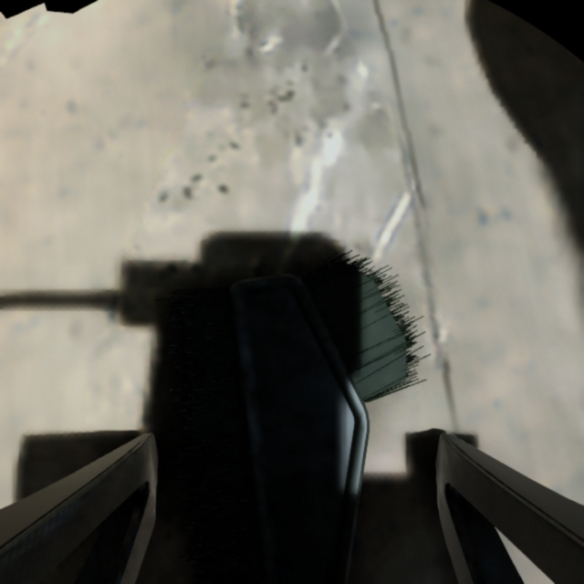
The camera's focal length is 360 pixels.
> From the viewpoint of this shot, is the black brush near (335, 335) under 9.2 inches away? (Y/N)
Y.
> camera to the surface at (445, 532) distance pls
Its depth is about 8.9 centimeters.
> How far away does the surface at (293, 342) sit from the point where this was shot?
That's 9.6 centimeters.
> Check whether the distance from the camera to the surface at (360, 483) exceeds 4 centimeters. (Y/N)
Y.
